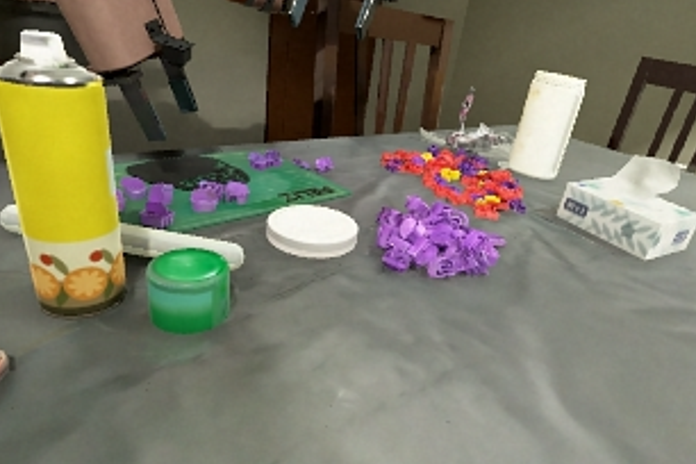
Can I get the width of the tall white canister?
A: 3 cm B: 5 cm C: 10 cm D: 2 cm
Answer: C
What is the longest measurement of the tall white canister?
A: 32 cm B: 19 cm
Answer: B
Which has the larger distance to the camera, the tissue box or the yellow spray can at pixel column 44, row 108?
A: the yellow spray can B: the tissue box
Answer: B
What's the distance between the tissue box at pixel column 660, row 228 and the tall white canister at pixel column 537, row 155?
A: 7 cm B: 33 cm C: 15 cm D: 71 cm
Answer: B
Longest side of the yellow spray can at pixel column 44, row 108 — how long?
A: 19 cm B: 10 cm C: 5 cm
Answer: A
